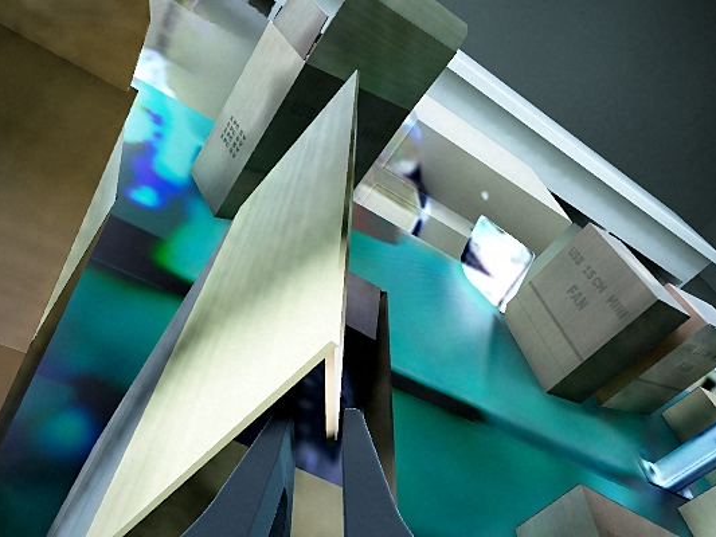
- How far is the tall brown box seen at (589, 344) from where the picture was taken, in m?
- The depth is 0.850 m.
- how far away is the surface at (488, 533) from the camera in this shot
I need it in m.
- Looks like 0.562 m.
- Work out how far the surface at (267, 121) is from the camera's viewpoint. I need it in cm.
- 63.0 cm.
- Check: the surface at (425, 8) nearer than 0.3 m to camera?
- no
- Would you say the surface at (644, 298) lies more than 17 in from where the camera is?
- yes
